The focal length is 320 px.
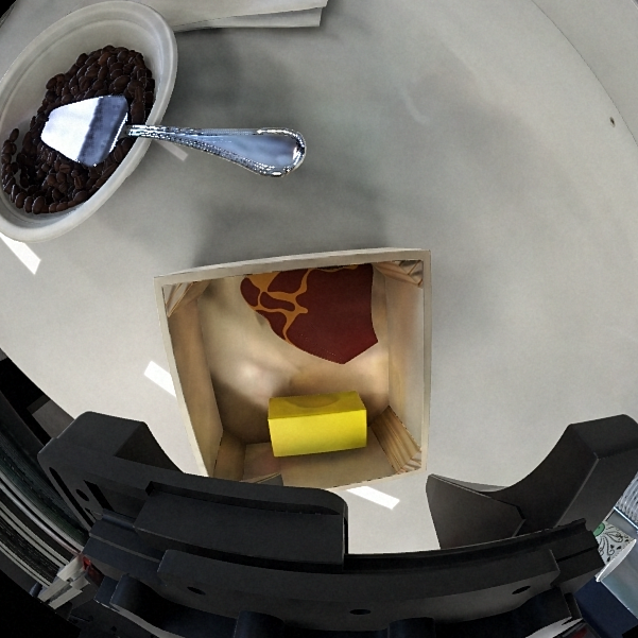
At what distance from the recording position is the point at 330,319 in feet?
0.639

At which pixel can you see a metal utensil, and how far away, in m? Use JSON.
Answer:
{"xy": [79, 126], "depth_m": 0.136}

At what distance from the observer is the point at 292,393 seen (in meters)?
0.214

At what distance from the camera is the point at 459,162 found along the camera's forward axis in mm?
198

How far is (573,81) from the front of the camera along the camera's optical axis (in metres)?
0.188

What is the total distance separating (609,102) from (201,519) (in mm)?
473

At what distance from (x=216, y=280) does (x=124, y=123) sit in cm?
11.1

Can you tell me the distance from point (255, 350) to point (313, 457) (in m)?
0.079

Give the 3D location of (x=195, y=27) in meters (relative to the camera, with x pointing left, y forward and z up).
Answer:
(0.094, 0.149, 0.205)

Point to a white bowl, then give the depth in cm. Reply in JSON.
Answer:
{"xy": [150, 41], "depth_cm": 11.9}

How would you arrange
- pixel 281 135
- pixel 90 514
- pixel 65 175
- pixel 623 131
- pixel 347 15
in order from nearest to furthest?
1. pixel 90 514
2. pixel 281 135
3. pixel 65 175
4. pixel 347 15
5. pixel 623 131

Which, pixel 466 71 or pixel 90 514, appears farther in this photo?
pixel 466 71

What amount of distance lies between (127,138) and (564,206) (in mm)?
333

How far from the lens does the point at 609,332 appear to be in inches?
9.96

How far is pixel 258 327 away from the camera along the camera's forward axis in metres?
0.202

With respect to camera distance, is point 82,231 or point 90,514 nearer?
point 90,514

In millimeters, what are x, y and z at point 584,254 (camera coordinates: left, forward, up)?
(-252, 228, 64)

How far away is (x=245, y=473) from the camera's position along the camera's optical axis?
185 mm

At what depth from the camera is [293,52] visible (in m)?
0.169
